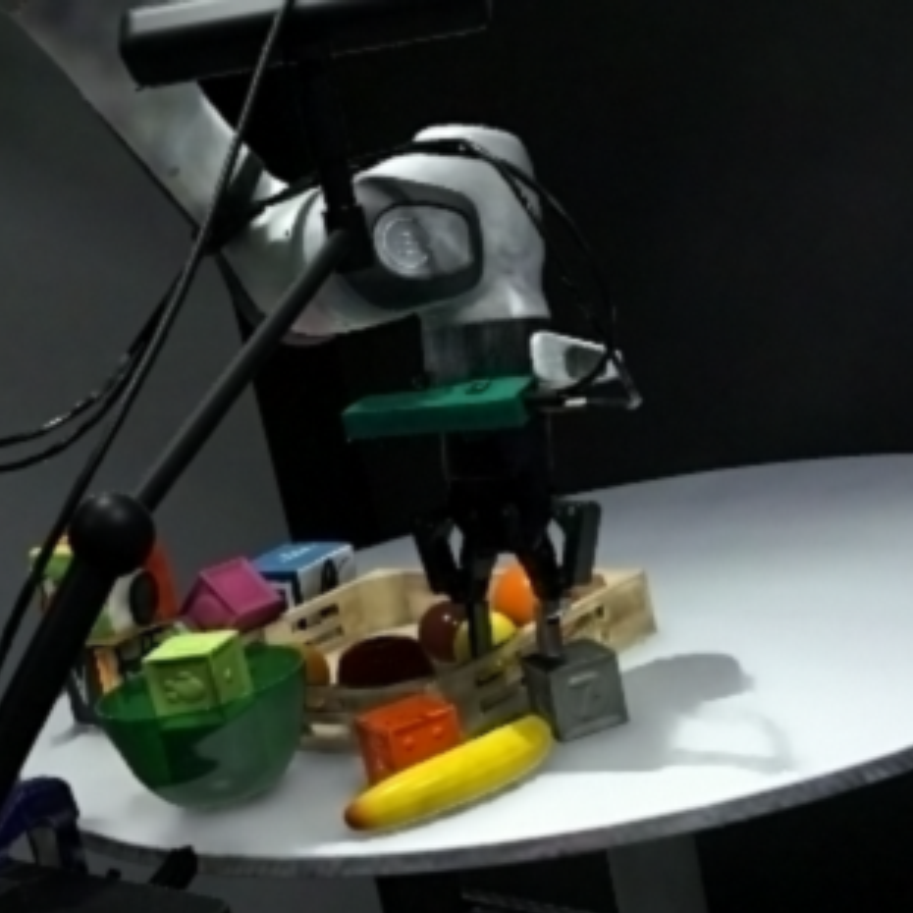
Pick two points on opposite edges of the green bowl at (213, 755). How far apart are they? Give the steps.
True size ≈ 13.1 cm
Edges: (120, 754), (303, 706)
Size in the image = √((303 − 120)² + (754 − 706)²) = 189 px
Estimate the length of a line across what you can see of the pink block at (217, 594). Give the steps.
True size ≈ 6.1 cm
Edges: (197, 574), (249, 626)
Size in the image = √((249 − 197)² + (626 − 574)²) = 74 px
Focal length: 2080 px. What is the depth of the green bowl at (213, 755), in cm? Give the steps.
Distance = focal length × true size ÷ size in the image = 2080 × 13.1 ÷ 189 = 144.2 cm
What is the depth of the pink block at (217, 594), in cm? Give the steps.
Distance = focal length × true size ÷ size in the image = 2080 × 6.1 ÷ 74 = 171.5 cm
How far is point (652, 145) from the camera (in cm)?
240.9
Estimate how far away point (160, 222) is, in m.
2.654
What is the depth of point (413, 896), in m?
3.016
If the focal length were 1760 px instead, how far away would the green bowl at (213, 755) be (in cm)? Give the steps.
Distance = focal length × true size ÷ size in the image = 1760 × 13.1 ÷ 189 = 122.0 cm
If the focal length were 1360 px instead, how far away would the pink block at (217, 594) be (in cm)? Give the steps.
Distance = focal length × true size ÷ size in the image = 1360 × 6.1 ÷ 74 = 112.1 cm
